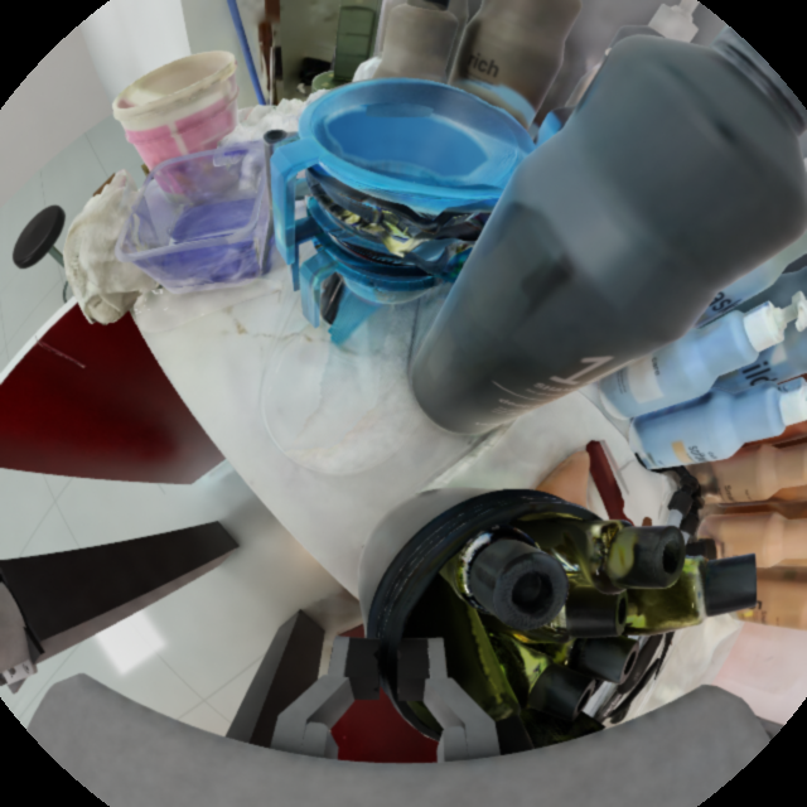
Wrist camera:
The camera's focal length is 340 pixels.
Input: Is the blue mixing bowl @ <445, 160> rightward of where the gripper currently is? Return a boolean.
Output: true
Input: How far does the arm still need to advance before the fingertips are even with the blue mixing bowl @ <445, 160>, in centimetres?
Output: Close to 16.2 centimetres.
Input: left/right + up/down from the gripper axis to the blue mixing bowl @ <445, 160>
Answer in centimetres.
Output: Go 3.3 centimetres to the right and 20.9 centimetres up.
